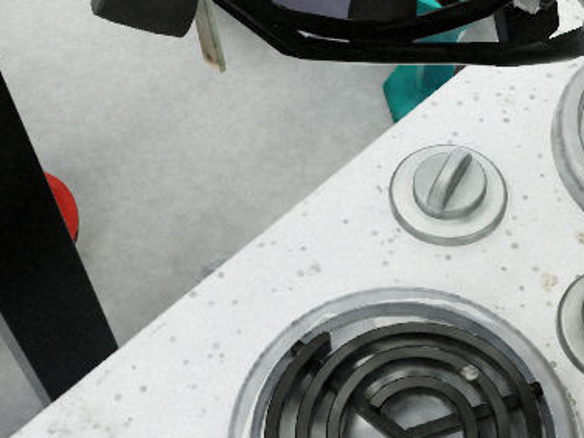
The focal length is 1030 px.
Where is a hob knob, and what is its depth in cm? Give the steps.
Location: (463, 188)
Endpoints: (413, 197), (485, 173)
Span in pixels = sqrt((485 - 413)^2 + (197 - 173)^2) = 76 px
Physical span: about 3.5 cm
Depth = focal length * physical span / span in pixels = 1030 * 3.5 / 76 = 47.4 cm
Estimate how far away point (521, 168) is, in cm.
48.0
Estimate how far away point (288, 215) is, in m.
0.472
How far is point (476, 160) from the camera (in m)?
0.470
